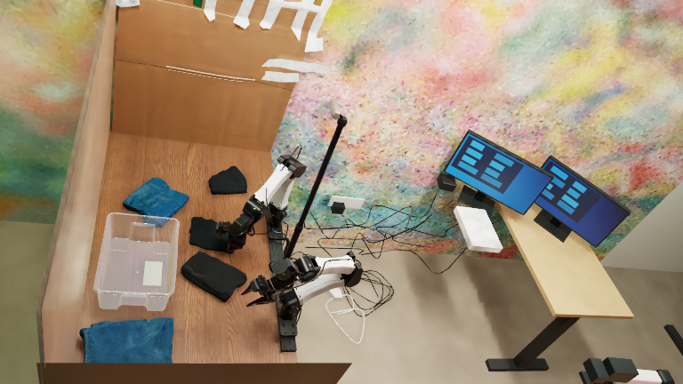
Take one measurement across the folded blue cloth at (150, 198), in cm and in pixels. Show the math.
Actual size ≈ 20.3 cm
Edge pixels: (136, 189), (175, 213)
Apparent size = √((175 − 136)² + (213 − 189)²) = 46 px
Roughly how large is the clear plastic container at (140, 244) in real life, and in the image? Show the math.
Actual size ≈ 27.9 cm
Edge pixels: (98, 259), (176, 267)
Apparent size = √((176 − 98)² + (267 − 259)²) = 78 px
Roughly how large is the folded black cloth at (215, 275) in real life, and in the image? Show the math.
Actual size ≈ 23.4 cm
Edge pixels: (188, 260), (236, 288)
Apparent size = √((236 − 188)² + (288 − 260)²) = 56 px
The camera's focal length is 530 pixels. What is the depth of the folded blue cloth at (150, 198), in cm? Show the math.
Depth = focal length × actual size ÷ apparent size = 530 × 20.3 ÷ 46 = 233.9 cm
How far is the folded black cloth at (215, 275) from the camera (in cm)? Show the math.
Depth = focal length × actual size ÷ apparent size = 530 × 23.4 ÷ 56 = 221.5 cm
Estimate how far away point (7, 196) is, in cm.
287.1
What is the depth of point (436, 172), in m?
3.320
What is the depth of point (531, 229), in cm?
324.6
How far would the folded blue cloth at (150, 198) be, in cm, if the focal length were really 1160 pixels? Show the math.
Depth = focal length × actual size ÷ apparent size = 1160 × 20.3 ÷ 46 = 511.9 cm
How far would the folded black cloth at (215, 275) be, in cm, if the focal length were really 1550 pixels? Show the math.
Depth = focal length × actual size ÷ apparent size = 1550 × 23.4 ÷ 56 = 647.7 cm
